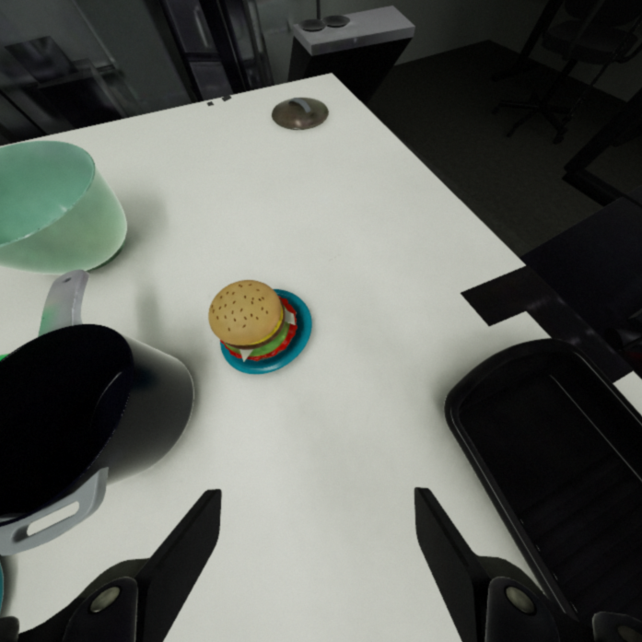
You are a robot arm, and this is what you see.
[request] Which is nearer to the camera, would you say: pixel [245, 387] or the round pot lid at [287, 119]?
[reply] Pretty sure it's pixel [245, 387].
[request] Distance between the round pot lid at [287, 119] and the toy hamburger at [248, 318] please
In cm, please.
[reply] roughly 44.8 centimetres
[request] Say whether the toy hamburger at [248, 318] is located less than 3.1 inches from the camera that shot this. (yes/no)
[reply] No
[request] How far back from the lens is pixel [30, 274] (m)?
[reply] It's roughly 0.292 metres from the lens.
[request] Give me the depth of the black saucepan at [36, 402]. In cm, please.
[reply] About 18.2 centimetres.
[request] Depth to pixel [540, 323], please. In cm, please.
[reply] Looks like 22.7 centimetres.
